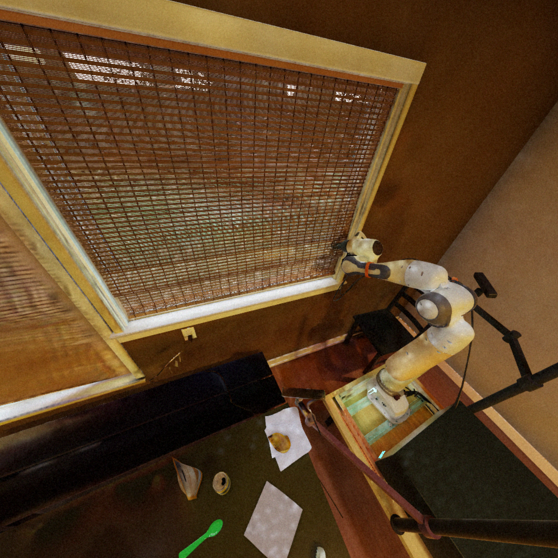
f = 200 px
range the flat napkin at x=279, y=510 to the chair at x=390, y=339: 148.2 centimeters
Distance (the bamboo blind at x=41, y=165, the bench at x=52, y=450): 143.2 centimeters
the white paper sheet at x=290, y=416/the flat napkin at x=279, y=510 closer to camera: The flat napkin
